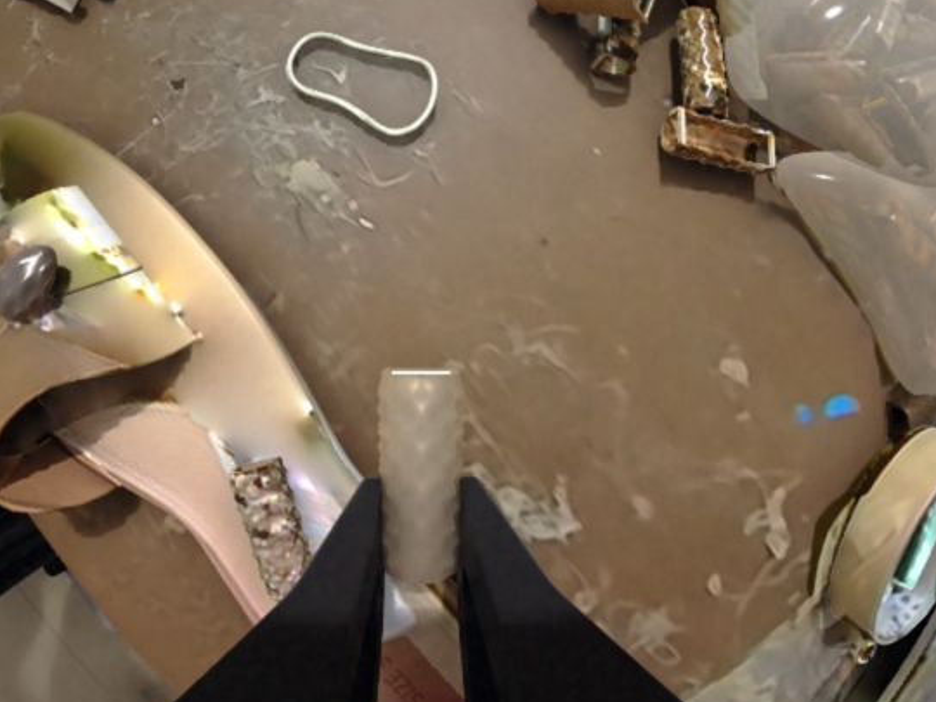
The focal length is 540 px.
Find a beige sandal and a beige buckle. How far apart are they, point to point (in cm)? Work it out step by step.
Beige sandal: pixel (23, 305), depth: about 10.1 cm
Beige buckle: pixel (430, 538), depth: about 8.1 cm
Difference across the image: about 10.1 cm
Depth difference = 10.1 - 8.1 = 2.0 cm
Straight-line distance = sqrt(difference across the image^2 + depth difference^2) = sqrt(10.1^2 + 2.0^2) = 10.3 cm
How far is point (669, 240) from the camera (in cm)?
14.4
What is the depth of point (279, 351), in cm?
13.3
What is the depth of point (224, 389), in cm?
13.1
